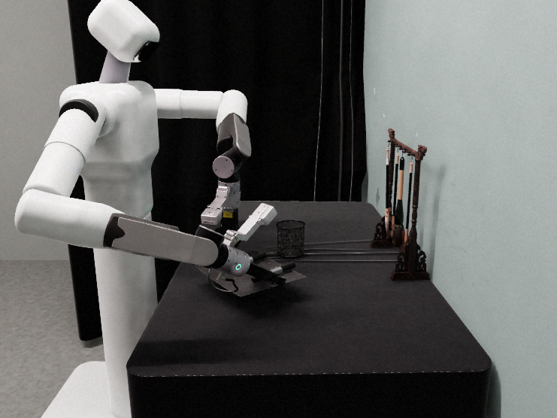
(1) Which sits further from the lens, the black mesh pen holder near column 295, row 254 or the spot at pixel column 531, row 88? Use a full sentence.
Solution: Measured from the camera, the farther of the spot at pixel column 531, row 88 and the black mesh pen holder near column 295, row 254 is the black mesh pen holder near column 295, row 254.
(2) Distance from the black mesh pen holder near column 295, row 254 to the dark brown brush rack near column 413, row 247 in m? Use a full sentence.
Solution: In the real scene, the dark brown brush rack near column 413, row 247 and the black mesh pen holder near column 295, row 254 are separated by 0.37 m, point to point.
(3) which is nearer, the spot at pixel column 466, row 74 or the dark brown brush rack near column 413, row 247
Use a full sentence.
Solution: From the camera's viewpoint, the closer of the spot at pixel column 466, row 74 and the dark brown brush rack near column 413, row 247 is the spot at pixel column 466, row 74.
(4) Which is closest to the camera between the spot at pixel column 161, row 183 and the spot at pixel column 550, row 62? Use a full sentence.
Solution: When the spot at pixel column 161, row 183 and the spot at pixel column 550, row 62 are compared by distance to the camera, the closer is the spot at pixel column 550, row 62.
(5) What's the depth to the spot at pixel column 437, row 165 in m? Use a full sentence.
Solution: In camera coordinates, the spot at pixel column 437, row 165 has a depth of 1.38 m.
(6) If I drew a straight line from the spot at pixel column 550, row 62 to the spot at pixel column 214, row 13, how long would it be in m? Use a full sentence.
Solution: Going straight from the spot at pixel column 550, row 62 to the spot at pixel column 214, row 13 covers 1.68 m.
(7) quick q: the spot at pixel column 487, row 317 farther from cam than the spot at pixel column 214, row 13?
Solution: No
(8) What is the direct line distance between the spot at pixel column 437, row 165 and the spot at pixel column 531, row 88 in m? Use a full sentence.
Solution: A string stretched from the spot at pixel column 437, row 165 to the spot at pixel column 531, row 88 would measure 0.49 m.
